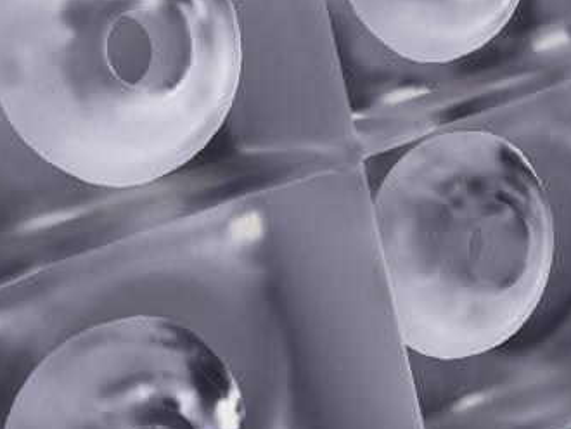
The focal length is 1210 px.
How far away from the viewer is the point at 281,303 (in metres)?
0.193

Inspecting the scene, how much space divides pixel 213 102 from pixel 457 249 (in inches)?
1.88

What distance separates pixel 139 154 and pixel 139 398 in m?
0.035

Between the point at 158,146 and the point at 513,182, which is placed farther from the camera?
the point at 513,182

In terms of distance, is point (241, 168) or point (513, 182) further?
point (513, 182)

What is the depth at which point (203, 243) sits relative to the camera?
0.607ft

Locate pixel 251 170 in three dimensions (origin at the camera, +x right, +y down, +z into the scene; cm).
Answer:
(-0.5, -0.6, 17.7)

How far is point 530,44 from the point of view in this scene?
214 millimetres

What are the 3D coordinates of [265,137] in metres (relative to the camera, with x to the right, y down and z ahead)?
(-0.003, -0.012, 0.189)

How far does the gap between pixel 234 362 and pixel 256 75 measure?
4.5 cm

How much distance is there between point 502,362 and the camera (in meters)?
0.216

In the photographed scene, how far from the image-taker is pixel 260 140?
0.618ft

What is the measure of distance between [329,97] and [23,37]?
4.6cm

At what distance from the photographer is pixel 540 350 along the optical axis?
221 millimetres

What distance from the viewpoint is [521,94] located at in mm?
200

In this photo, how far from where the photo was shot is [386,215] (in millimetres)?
196

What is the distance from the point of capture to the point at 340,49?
0.639 ft

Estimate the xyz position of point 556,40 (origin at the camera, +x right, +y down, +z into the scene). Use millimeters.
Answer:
(49, -31, 217)

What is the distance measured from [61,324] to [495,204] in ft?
0.240

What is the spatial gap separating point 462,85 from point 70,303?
7.5cm
